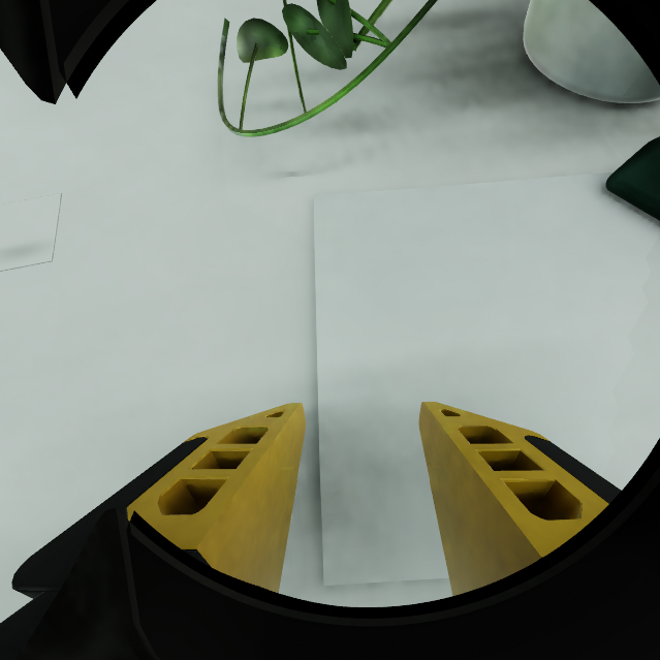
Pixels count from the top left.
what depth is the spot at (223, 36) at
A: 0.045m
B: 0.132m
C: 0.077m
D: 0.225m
D

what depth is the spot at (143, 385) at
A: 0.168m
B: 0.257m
A

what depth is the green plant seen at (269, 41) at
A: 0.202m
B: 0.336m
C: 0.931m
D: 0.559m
A

